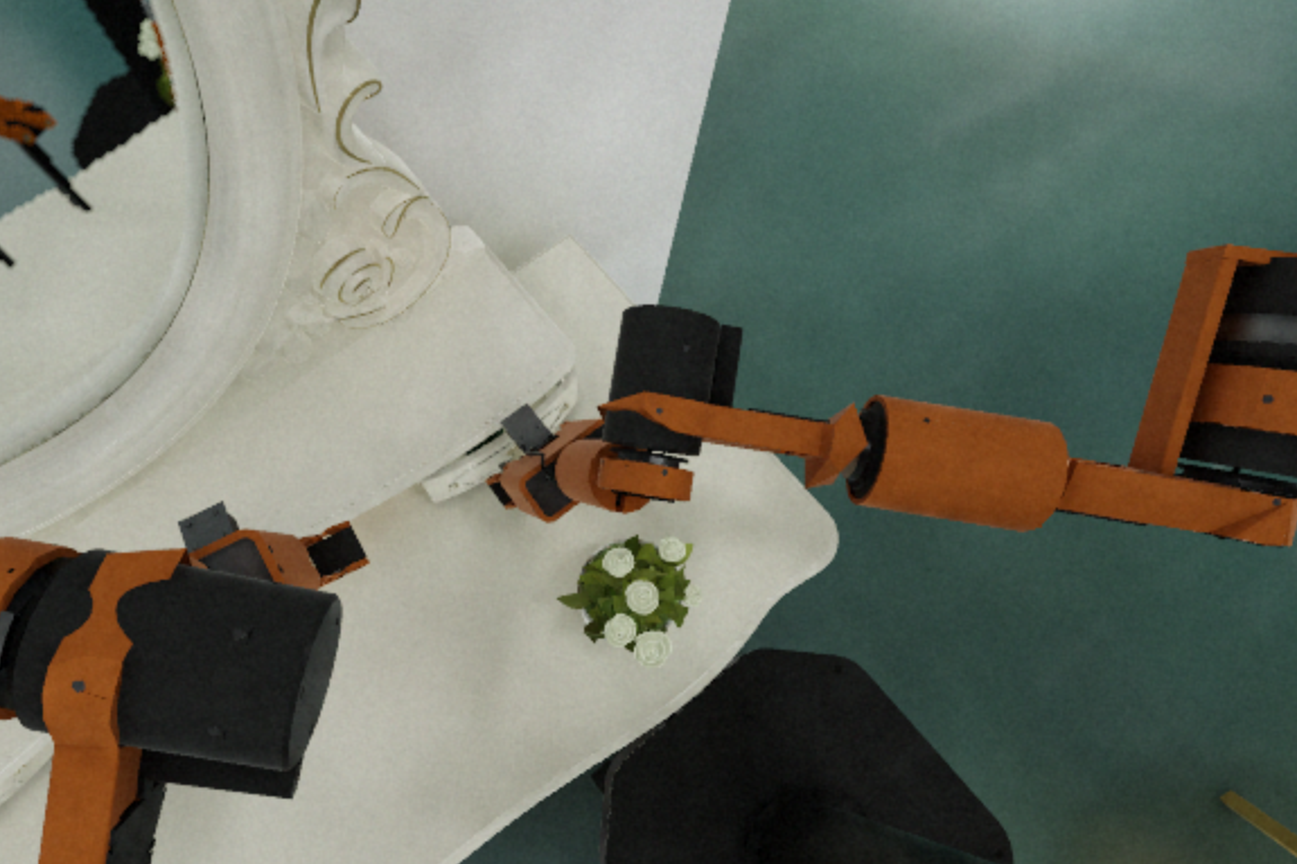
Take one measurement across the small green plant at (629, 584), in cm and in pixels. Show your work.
Actual size ≈ 10.3 cm
Edges: (586, 559), (684, 617)
Size in the image = sqrt((684 - 586)^2 + (617 - 559)^2) = 114 px
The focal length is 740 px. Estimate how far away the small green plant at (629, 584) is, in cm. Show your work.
Depth = focal length * actual size / size in the image = 740 * 10.3 / 114 = 66.9 cm
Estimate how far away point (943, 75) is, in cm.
190.5
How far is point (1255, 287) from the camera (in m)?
0.362
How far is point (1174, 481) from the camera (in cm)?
36.9
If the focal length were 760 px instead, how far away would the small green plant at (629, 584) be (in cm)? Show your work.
Depth = focal length * actual size / size in the image = 760 * 10.3 / 114 = 68.7 cm
